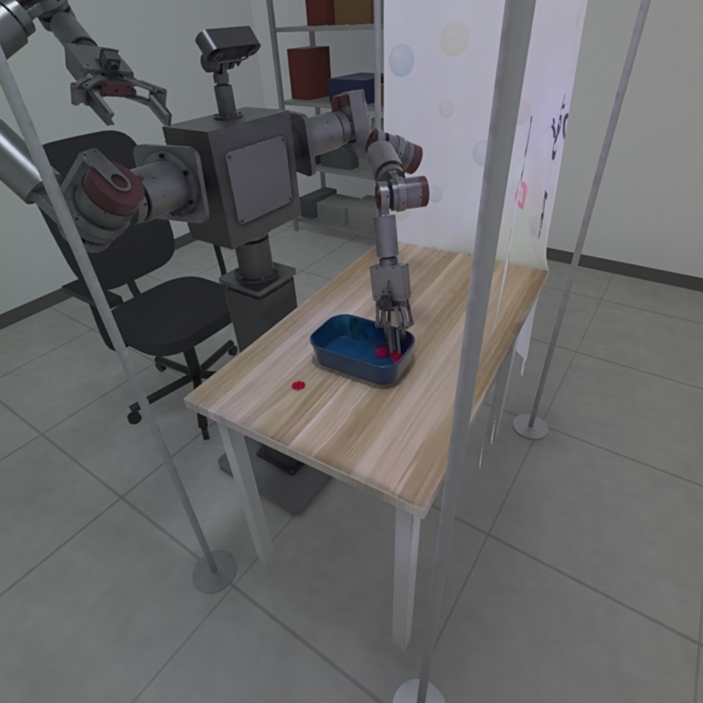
(1) 1.4 m — is the surface at column 102, row 294 closer than that to the camera?
Solution: yes
(2) Where along the depth axis is the dark blue storage box located at column 349, row 345, counting from the camera?
Solution: around 1.186 m
(3) Does the camera see the surface at column 315, row 395 at a greater distance than the surface at column 220, row 300?
Solution: no
(4) From the surface at column 366, row 390, how far is the dark blue storage box located at column 349, row 345?
Solution: around 0.177 m
(5) If I'm looking through this camera, how far away is the surface at column 478, row 300?
Solution: around 0.434 m
(6) Do you think the surface at column 165, row 292 or the surface at column 366, row 390 is closer to the camera?
Solution: the surface at column 366, row 390
(7) If I'm looking through this camera, how far away is the surface at column 384, row 403?
Solution: around 1.012 m
